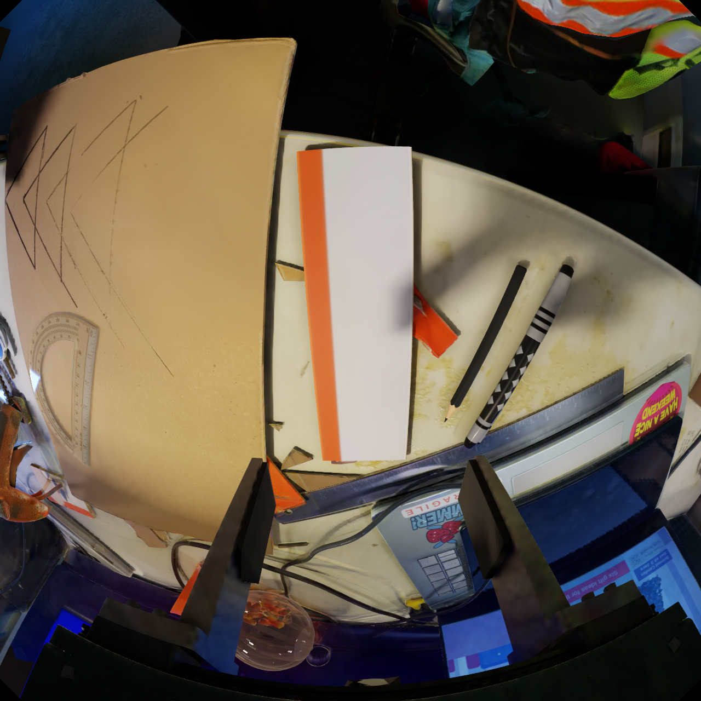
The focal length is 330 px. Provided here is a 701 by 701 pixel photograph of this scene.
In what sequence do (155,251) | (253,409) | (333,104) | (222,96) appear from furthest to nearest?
(333,104) → (253,409) → (155,251) → (222,96)

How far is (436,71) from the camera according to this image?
71.0cm

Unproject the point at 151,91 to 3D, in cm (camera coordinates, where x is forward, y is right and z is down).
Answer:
(12.7, -11.7, -15.3)

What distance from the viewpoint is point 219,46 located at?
0.400 feet

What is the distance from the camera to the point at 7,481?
0.585ft

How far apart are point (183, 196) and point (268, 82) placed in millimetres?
79

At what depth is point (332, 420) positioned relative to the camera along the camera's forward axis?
210 millimetres

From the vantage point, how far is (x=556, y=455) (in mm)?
214

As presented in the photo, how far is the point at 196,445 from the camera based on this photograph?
0.21m

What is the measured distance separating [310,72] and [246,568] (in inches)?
34.30

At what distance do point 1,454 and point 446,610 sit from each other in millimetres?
486

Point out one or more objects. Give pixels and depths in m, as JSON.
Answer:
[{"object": "black tablet", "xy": [574, 530], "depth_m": 0.245}, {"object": "metal ruler", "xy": [535, 424], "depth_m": 0.215}, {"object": "clear protractor", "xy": [45, 332], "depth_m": 0.182}, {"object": "orange glue gun", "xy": [13, 501], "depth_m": 0.177}, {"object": "white strip", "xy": [350, 286], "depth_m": 0.176}, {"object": "brown cardboard sheet", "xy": [96, 210], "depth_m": 0.152}]

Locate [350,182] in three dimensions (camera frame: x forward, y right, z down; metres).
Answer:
(0.153, 0.000, -0.085)

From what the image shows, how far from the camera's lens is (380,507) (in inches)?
9.25

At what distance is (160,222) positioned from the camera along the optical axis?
15.8cm

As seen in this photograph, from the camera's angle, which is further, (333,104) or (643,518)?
(333,104)

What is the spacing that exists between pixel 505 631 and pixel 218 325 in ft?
1.38

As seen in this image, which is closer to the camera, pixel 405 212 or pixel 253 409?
pixel 405 212
